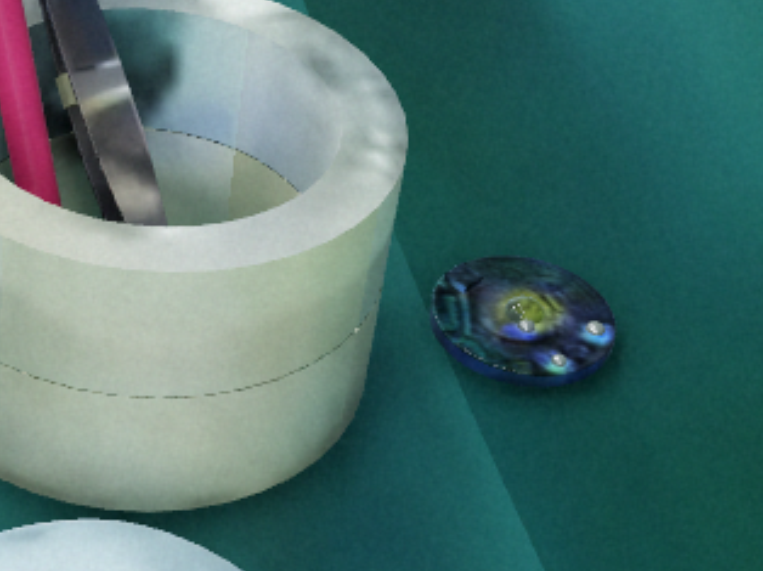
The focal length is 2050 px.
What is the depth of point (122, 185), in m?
0.406
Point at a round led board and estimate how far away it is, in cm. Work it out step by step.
Pixel: (560, 326)
Edge pixels: (430, 320), (614, 320)
Size in pixels = 614 - 430 = 184 px
Real size: about 4.1 cm
Distance = focal length * real size / size in pixels = 2050 * 4.1 / 184 = 45.7 cm
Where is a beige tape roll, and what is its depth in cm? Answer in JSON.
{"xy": [27, 411], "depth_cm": 38.4}
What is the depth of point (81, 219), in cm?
36.6
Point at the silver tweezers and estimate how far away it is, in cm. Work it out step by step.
Pixel: (115, 171)
Edge pixels: (56, 68), (116, 48)
Size in pixels = sqrt((116 - 56)^2 + (68 - 48)^2) = 63 px
Real size: about 1.3 cm
Distance = focal length * real size / size in pixels = 2050 * 1.3 / 63 = 42.3 cm
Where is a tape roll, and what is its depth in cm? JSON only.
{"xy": [178, 49], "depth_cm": 42.7}
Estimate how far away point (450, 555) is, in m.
0.396
